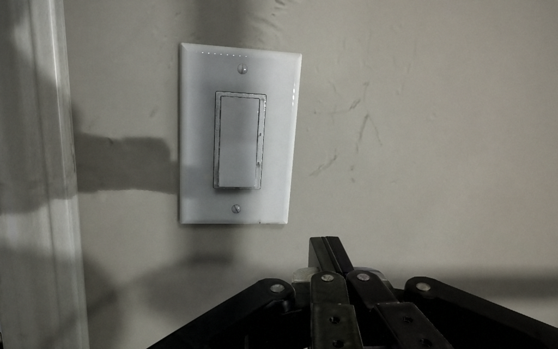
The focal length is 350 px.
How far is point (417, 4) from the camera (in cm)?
24.2
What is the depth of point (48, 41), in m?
0.198
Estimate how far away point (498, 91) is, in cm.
27.1
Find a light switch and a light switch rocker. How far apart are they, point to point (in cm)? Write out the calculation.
Light switch: pixel (278, 113), depth: about 23.9 cm
Light switch rocker: pixel (240, 123), depth: about 23.4 cm
Difference across the image: about 2.6 cm
Depth difference = 23.9 - 23.4 = 0.5 cm
Total distance = sqrt(difference across the image^2 + depth difference^2) = sqrt(2.6^2 + 0.5^2) = 2.6 cm
